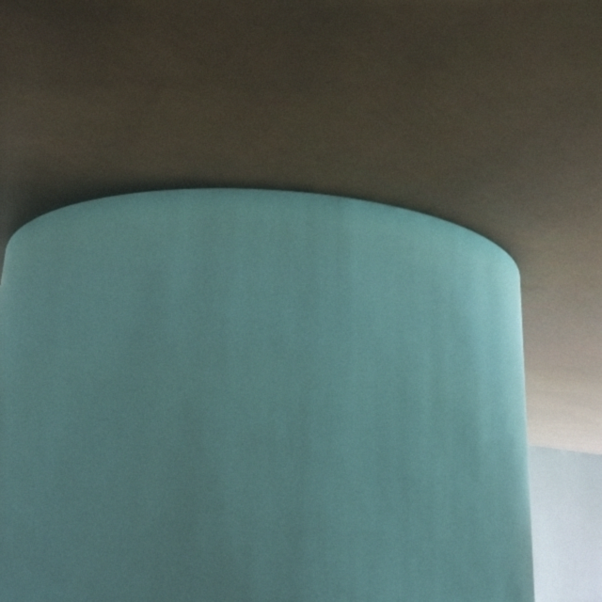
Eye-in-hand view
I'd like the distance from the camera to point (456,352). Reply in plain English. Maybe 63 mm.
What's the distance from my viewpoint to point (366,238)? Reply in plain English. 61 mm.
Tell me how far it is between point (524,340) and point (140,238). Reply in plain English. Straight line: 79 mm.
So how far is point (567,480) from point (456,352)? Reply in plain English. About 631 mm.
